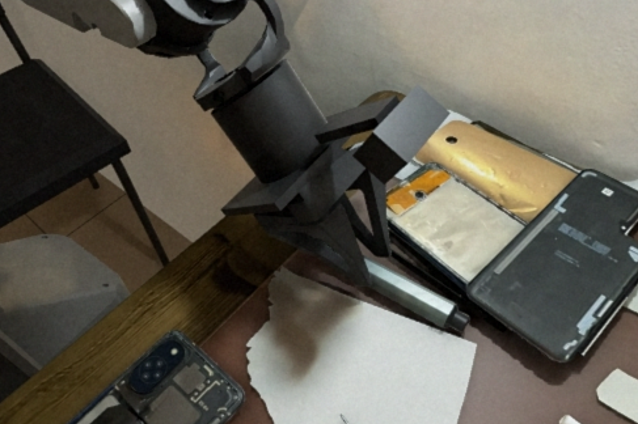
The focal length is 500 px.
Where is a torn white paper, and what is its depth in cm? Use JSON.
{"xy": [380, 388], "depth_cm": 31.4}
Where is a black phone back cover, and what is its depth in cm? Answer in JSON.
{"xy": [594, 275], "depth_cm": 33.6}
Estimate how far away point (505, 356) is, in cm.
32.3
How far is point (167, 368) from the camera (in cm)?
32.6
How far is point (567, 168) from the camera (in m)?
0.413
